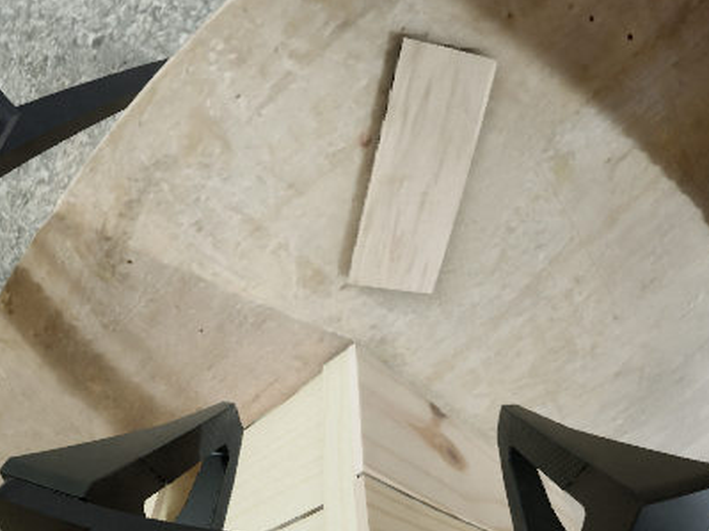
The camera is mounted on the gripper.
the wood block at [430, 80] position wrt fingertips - 3.2 centimetres right / 11.4 centimetres up / 15.0 centimetres forward
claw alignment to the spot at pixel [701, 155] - 24.8 centimetres right / 7.7 centimetres up
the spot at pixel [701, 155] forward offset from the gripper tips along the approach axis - 18.5 centimetres
